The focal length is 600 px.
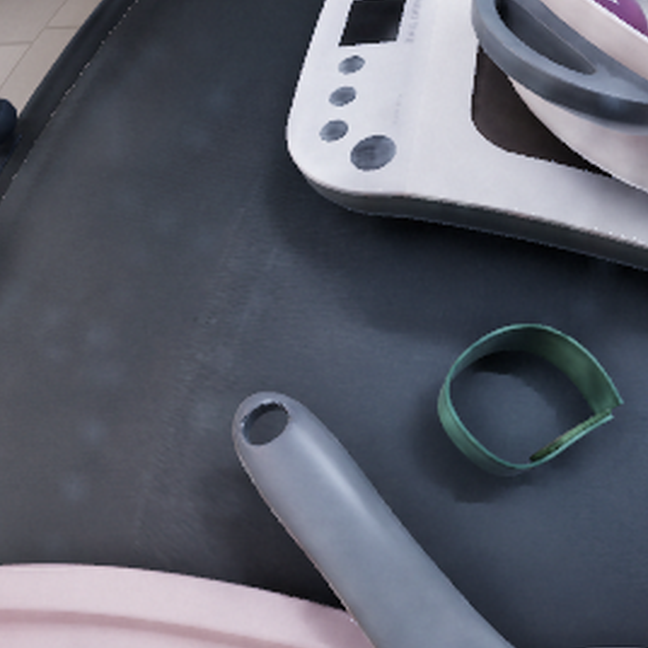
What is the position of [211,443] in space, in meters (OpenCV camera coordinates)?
(-0.033, 0.034, 0.169)

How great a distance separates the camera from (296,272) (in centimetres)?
18.7

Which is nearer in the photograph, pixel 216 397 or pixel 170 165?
pixel 216 397

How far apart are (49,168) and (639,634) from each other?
0.854 ft

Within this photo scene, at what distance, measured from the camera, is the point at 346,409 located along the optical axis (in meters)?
0.170

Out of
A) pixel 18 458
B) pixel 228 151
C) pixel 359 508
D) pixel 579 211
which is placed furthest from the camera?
pixel 228 151

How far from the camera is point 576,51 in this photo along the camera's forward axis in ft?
0.369

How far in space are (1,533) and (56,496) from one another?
0.081ft

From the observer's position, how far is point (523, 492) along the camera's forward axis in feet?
0.518

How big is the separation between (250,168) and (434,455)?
0.115m

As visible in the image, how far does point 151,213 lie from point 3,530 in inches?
4.53

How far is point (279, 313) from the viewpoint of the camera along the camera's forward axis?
182 mm

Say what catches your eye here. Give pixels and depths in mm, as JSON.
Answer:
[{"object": "green band", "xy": [603, 390], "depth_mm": 152}]

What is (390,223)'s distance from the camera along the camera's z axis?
0.626ft

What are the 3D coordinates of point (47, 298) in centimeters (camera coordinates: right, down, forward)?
(-9.4, -1.3, 19.2)

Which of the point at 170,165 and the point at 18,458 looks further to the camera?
the point at 170,165

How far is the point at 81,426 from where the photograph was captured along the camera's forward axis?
0.573 ft

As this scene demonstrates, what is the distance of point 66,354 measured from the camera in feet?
0.603
